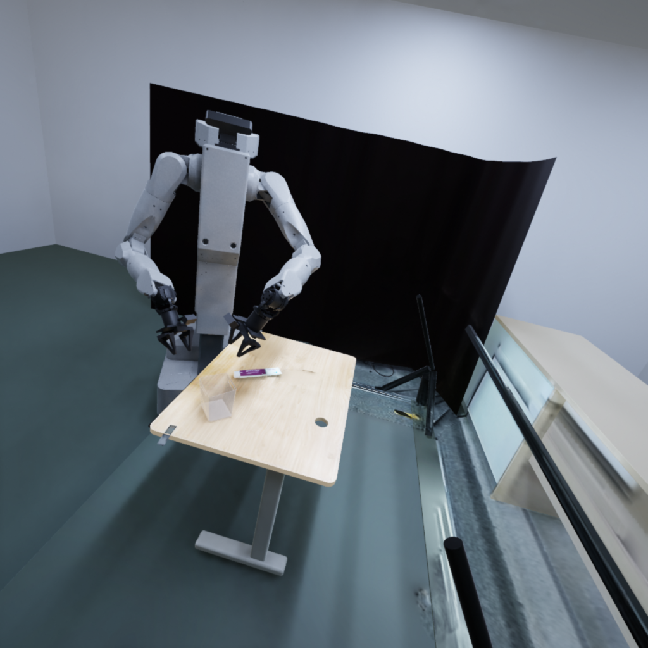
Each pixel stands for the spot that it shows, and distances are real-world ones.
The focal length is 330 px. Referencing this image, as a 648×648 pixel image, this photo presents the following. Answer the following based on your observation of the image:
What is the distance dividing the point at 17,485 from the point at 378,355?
2.349 metres

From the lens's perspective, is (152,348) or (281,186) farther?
(152,348)

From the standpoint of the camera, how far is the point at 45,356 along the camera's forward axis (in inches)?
83.34

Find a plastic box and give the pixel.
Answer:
[216,394]

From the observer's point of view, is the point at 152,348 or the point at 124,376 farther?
the point at 152,348

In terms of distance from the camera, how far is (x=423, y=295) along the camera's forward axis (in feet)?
8.796

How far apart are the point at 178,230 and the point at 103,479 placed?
6.195 feet

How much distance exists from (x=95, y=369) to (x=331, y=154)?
7.023 feet

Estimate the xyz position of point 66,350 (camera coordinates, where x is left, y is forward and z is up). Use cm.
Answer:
(170.6, 221.0, -17.8)

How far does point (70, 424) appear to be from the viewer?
5.558 ft

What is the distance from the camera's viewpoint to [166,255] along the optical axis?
277.3 cm

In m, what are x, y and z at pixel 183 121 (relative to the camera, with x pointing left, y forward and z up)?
(0.994, 2.369, 1.438)

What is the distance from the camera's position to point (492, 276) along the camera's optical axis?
7.029 feet

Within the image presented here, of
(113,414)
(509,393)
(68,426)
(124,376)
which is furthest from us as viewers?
(124,376)

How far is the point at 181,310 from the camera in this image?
9.719ft

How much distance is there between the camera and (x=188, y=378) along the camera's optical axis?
1821 millimetres

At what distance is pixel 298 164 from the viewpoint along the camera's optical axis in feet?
7.946

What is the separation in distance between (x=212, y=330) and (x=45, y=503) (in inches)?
37.57
